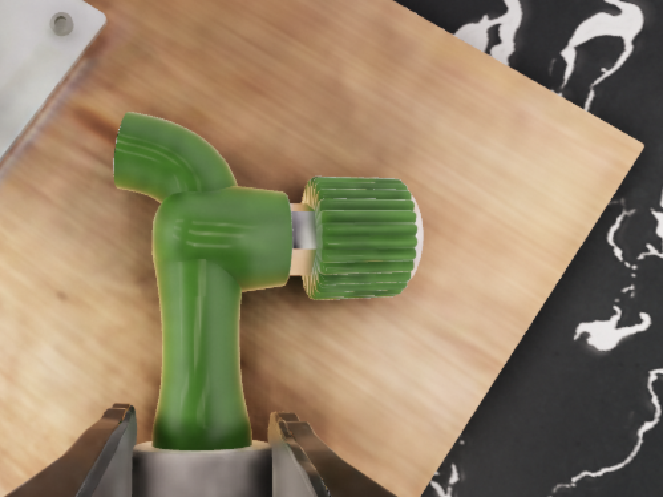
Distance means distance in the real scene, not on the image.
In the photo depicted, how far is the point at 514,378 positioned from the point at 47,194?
16.5 centimetres

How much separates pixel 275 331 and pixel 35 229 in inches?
3.36

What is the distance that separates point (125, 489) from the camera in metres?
0.113

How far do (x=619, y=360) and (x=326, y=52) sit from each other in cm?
13.9

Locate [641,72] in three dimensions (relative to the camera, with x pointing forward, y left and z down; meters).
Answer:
(0.225, -0.101, -0.060)

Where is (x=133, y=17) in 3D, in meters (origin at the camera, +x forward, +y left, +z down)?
(0.182, 0.071, -0.080)

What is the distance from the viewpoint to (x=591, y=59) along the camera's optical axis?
223mm

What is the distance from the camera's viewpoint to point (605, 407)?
196 mm

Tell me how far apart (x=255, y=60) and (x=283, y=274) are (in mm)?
83

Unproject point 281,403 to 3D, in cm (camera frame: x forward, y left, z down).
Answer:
(16.3, 1.7, 4.8)

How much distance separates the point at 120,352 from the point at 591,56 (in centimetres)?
19.4

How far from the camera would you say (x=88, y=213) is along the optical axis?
0.165 meters

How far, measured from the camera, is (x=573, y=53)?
223 millimetres

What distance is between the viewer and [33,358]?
0.497 feet

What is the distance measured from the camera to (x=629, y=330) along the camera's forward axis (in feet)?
0.667

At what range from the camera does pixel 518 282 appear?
185 millimetres

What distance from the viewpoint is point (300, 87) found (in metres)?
0.187
